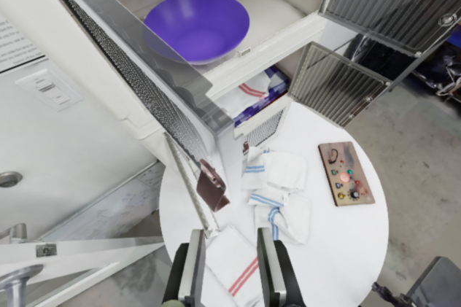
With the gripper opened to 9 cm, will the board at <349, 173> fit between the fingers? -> no
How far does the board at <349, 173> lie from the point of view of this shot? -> about 79.8 cm
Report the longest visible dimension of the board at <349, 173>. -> about 26.4 cm
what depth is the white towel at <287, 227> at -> about 63.6 cm
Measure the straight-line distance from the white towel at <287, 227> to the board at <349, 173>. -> about 37.2 cm
